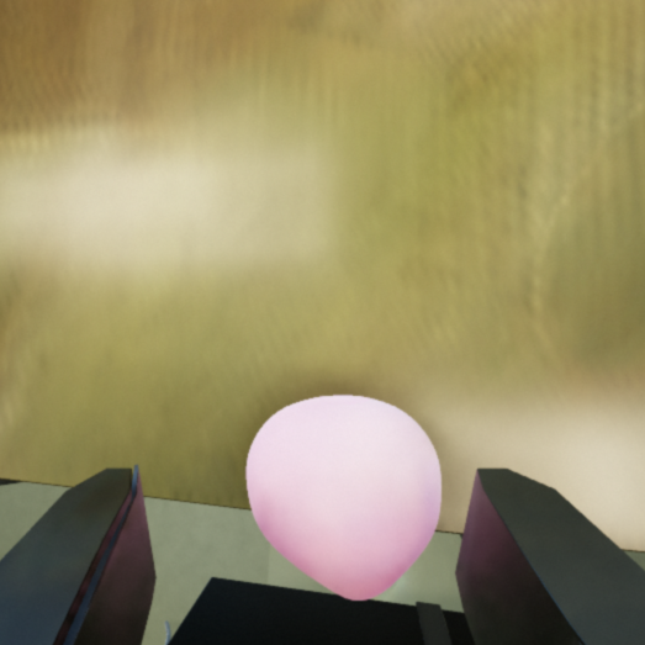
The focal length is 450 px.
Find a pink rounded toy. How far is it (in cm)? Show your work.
Pixel: (373, 459)
Edge pixels: (267, 420), (422, 549)
Apparent size = sqrt((422 - 267)^2 + (549 - 420)^2) = 202 px
Real size: about 3.8 cm
Distance from the camera = focal length * real size / apparent size = 450 * 3.8 / 202 = 8.5 cm
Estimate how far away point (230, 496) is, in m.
0.124
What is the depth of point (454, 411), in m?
0.117
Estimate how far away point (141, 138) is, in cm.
14.1
